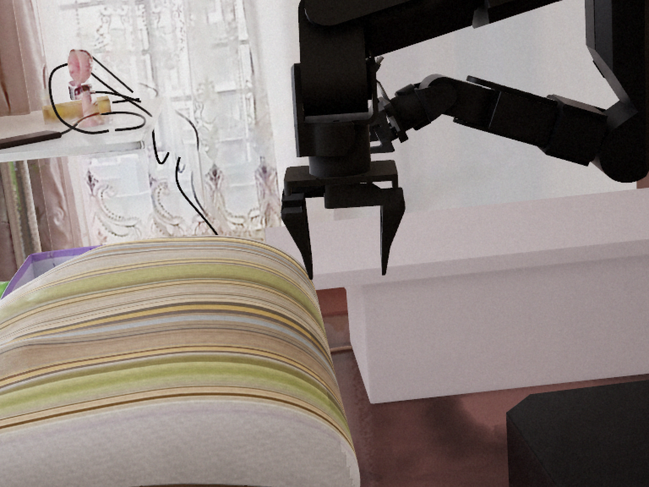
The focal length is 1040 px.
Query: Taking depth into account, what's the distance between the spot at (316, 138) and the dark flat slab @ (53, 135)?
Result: 5.1 feet
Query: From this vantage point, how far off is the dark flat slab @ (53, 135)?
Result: 7.7 feet
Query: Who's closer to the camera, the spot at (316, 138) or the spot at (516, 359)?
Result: the spot at (316, 138)
